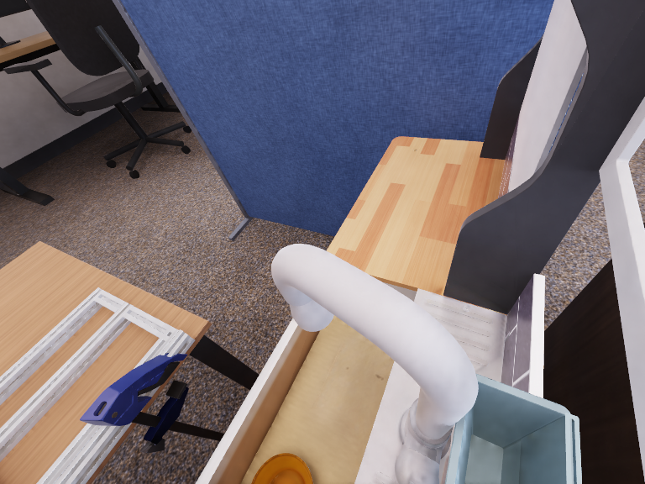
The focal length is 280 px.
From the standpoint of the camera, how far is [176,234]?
4.848ft

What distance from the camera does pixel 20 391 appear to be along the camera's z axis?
433 mm

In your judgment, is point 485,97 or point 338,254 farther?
point 485,97

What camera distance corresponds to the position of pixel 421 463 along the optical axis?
8.57 inches

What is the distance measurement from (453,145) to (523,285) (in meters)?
0.401

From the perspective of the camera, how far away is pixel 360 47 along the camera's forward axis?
0.579m

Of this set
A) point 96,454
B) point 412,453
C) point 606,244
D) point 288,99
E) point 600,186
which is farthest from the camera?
point 600,186

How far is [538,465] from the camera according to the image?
14.9 cm

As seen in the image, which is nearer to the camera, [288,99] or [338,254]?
[338,254]

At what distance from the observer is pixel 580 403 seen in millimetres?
389

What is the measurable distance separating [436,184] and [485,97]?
212mm

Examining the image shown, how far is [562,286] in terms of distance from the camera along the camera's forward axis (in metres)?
0.832

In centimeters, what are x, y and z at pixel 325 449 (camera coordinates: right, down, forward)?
(0.7, 27.6, 36.7)

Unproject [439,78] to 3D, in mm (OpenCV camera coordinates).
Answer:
(245, -335, 546)

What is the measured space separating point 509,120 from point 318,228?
80.7 cm

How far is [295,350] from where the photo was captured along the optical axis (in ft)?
1.365

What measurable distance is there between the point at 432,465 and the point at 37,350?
1.837ft
